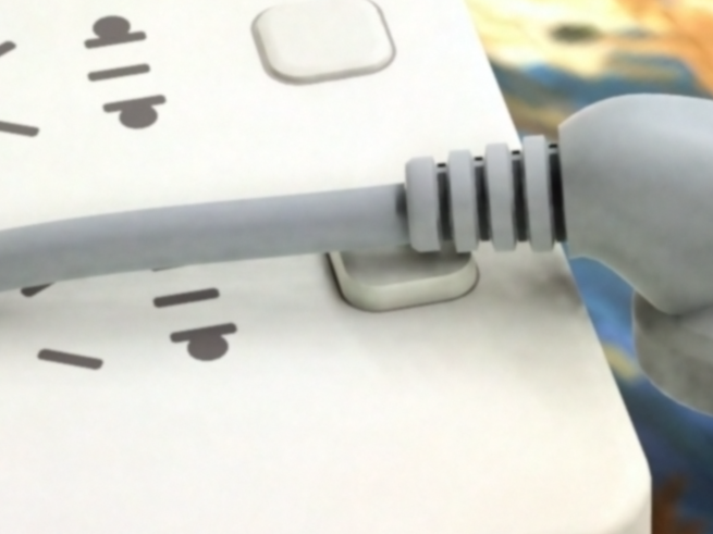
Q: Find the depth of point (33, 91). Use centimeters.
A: 57
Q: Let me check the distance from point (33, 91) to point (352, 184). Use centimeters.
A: 4
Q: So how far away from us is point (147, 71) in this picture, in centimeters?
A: 57
